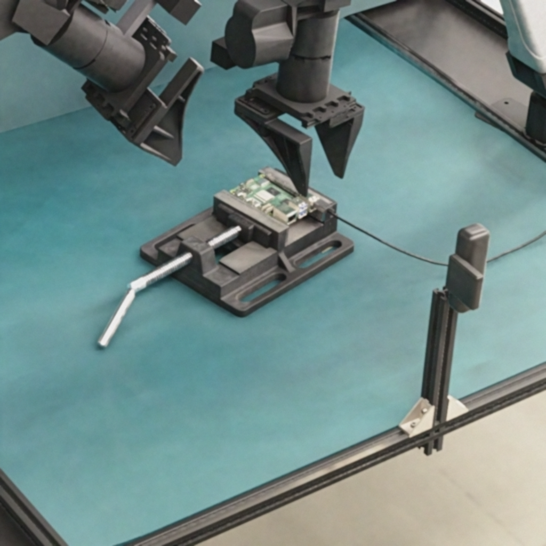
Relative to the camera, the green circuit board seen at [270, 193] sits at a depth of 7.4 feet.
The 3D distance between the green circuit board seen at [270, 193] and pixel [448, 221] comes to 0.7 feet.
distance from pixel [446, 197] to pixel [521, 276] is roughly 0.6 feet
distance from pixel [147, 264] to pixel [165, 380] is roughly 0.7 feet
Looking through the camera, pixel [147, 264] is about 7.3 feet away.
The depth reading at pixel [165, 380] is 6.8 feet.
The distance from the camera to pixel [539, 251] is 7.5 feet.
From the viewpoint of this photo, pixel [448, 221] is 7.6 feet away.
